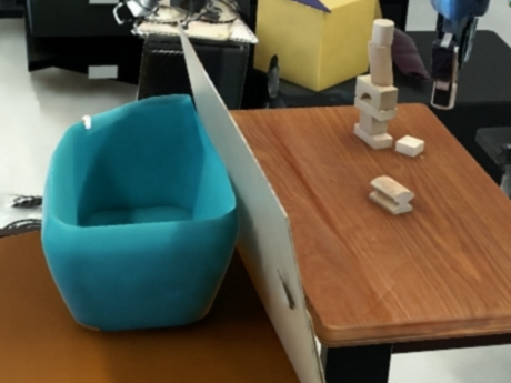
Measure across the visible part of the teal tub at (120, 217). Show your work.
True span ≈ 25.6 cm
Opposite edges: (42, 246), (233, 192)
Span in pixels = √((233 - 42)² + (246 - 192)²) = 198 px
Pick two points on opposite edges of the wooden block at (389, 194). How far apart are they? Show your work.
True span ≈ 6.4 cm
Opposite edges: (371, 182), (412, 210)
Span in pixels = √((412 - 371)² + (210 - 182)²) = 50 px
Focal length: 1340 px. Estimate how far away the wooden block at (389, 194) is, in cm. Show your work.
Distance from the camera = focal length × true span / span in pixels = 1340 × 6.4 / 50 = 171.5 cm
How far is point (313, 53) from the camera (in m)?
2.92
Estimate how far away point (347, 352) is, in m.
1.52
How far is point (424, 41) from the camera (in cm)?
328.0
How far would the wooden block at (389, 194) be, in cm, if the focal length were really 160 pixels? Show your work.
Distance from the camera = focal length × true span / span in pixels = 160 × 6.4 / 50 = 20.5 cm
